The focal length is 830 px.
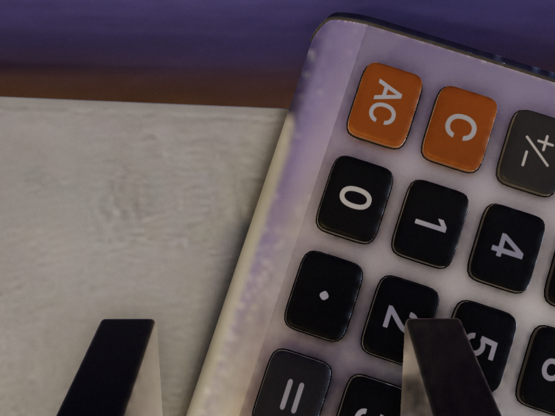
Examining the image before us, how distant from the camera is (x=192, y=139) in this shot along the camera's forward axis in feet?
0.52

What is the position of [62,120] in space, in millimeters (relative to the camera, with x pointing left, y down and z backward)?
(41, -16, -157)

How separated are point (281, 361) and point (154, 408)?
36 mm

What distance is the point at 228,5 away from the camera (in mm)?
166

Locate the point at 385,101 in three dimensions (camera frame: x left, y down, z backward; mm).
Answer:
(-19, -19, -146)

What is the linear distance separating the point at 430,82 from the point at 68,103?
0.07 metres

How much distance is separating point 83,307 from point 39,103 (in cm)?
3.9

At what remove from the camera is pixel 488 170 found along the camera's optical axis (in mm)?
146

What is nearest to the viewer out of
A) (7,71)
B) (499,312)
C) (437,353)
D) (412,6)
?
(437,353)

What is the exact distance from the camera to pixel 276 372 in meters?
0.14

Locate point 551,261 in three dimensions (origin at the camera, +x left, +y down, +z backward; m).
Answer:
(-0.048, 0.009, -0.144)

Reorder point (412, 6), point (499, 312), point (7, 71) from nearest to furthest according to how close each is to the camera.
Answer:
1. point (499, 312)
2. point (412, 6)
3. point (7, 71)

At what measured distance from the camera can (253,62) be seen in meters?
0.20

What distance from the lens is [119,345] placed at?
0.10 meters

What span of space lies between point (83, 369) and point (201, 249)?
0.199 ft

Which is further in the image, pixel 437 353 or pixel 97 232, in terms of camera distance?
pixel 97 232

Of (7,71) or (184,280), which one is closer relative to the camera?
(184,280)

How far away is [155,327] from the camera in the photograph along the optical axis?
0.11m

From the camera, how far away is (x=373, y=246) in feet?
0.47

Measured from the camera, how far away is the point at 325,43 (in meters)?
0.15

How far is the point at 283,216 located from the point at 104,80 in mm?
95

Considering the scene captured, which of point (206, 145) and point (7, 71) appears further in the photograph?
point (7, 71)
